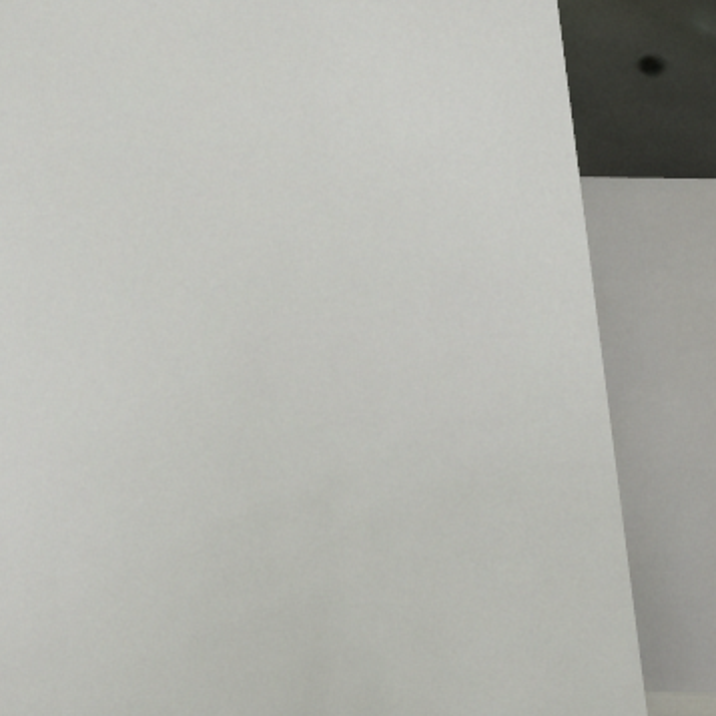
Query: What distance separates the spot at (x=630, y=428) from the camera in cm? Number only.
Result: 22.5
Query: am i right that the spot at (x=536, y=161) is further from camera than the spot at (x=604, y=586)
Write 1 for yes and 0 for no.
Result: 1
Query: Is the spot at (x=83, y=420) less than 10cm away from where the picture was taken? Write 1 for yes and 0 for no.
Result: 0
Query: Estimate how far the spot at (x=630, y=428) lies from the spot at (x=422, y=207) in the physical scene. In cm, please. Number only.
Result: 7.1
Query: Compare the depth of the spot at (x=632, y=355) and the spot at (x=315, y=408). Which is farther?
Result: spot at (x=632, y=355)
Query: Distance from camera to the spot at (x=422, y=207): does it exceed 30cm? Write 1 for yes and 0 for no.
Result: 0
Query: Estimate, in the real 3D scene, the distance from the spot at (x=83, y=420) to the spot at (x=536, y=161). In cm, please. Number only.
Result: 7.6
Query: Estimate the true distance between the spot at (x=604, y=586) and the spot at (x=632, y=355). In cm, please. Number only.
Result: 8.6
